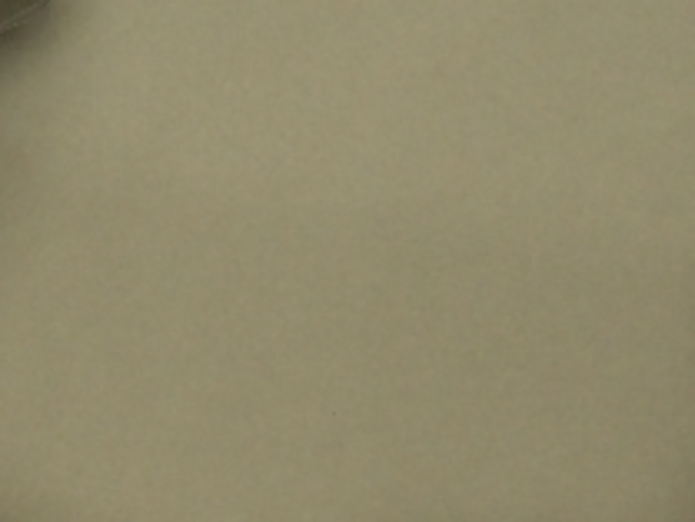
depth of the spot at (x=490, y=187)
approximately 26.0 centimetres
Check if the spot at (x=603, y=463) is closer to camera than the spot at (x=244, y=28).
yep
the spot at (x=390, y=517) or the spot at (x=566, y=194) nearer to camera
the spot at (x=390, y=517)
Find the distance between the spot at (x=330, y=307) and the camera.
approximately 24.4 centimetres
